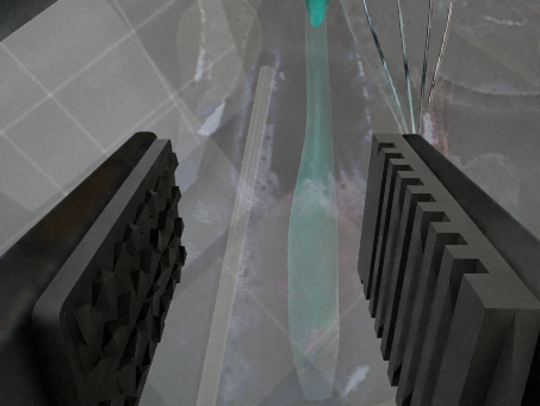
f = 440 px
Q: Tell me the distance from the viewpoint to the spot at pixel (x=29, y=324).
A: around 3.1 cm
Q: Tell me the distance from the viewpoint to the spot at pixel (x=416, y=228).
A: around 4.5 cm
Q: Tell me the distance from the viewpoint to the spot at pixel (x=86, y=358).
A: around 3.5 cm
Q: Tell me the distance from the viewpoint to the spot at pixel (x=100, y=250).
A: around 3.8 cm
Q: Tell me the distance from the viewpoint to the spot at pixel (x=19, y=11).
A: around 20.0 cm
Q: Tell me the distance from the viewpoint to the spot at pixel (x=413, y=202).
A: around 4.7 cm
